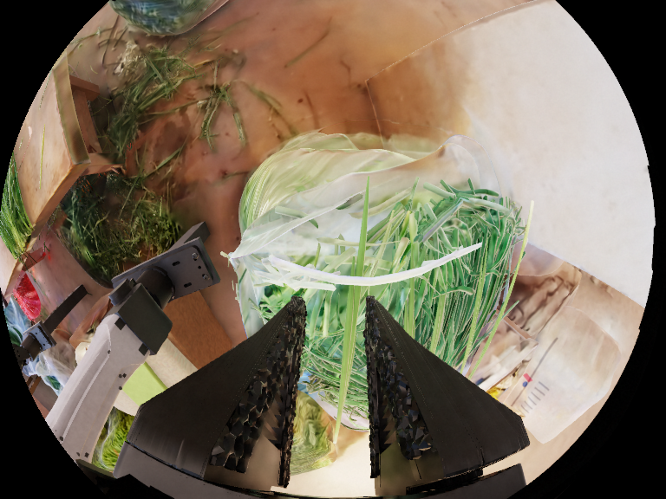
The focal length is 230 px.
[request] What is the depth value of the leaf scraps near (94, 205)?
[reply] 0.422 metres
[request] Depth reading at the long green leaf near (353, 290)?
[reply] 0.156 metres
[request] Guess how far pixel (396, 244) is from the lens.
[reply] 0.185 metres
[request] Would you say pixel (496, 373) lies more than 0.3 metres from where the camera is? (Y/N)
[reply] Y
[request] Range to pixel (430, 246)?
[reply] 0.152 metres
